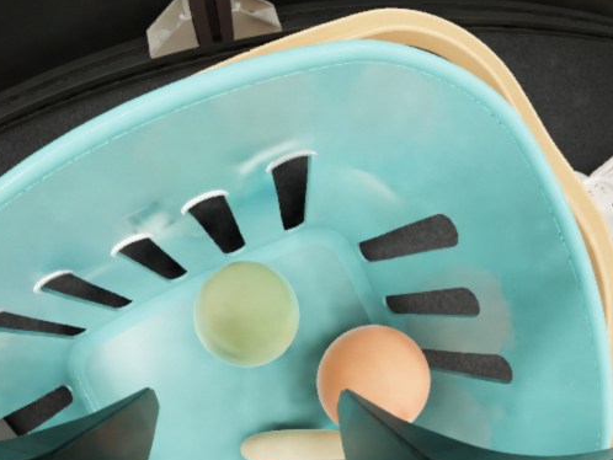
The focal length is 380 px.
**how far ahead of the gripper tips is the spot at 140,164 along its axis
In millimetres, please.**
19 mm

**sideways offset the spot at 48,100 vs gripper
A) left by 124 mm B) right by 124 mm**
A) left by 124 mm

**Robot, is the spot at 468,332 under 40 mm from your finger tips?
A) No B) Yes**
A) No

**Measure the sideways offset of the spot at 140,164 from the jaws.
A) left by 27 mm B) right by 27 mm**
A) left by 27 mm

